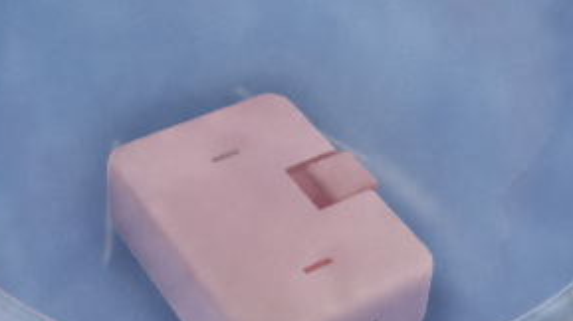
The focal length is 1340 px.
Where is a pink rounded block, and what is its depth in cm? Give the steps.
Location: (195, 193)
Endpoints: (171, 307), (364, 168)
Size in the image = √((364 - 171)² + (307 - 168)²) = 238 px
Real size ≈ 5.1 cm
Depth = focal length × real size / size in the image = 1340 × 5.1 / 238 = 28.7 cm
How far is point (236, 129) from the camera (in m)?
0.301
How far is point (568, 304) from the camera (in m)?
0.213
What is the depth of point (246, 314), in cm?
25.9
